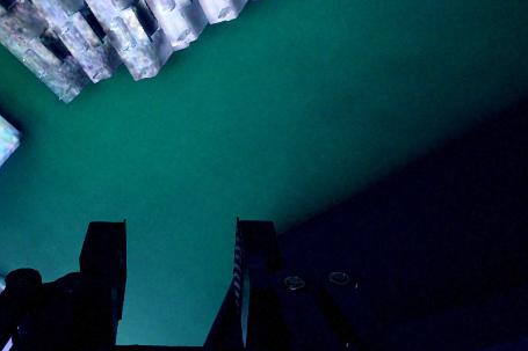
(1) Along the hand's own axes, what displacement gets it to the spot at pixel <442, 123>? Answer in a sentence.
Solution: The hand-frame displacement from the fingertips to the spot at pixel <442, 123> is 4.7 in to the right, 1.2 in down and 6.1 in forward.
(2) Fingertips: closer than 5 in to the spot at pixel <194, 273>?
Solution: No.
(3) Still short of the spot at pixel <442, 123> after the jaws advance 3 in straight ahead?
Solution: Yes.
